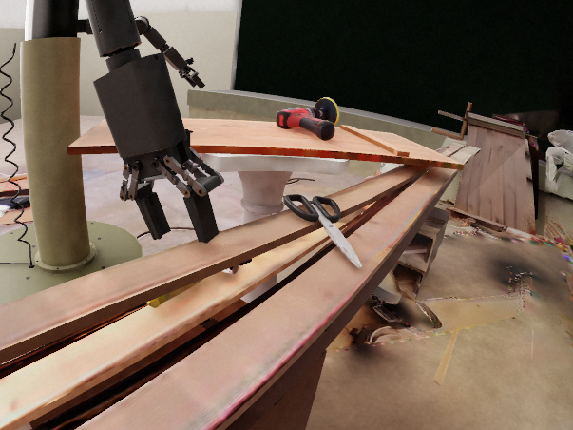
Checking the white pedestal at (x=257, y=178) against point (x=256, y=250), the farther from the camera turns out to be the white pedestal at (x=257, y=178).
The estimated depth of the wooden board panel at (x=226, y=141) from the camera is 77 cm.
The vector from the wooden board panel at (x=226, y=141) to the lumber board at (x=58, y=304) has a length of 56 cm.
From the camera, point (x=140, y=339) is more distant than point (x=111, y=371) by 5 cm.
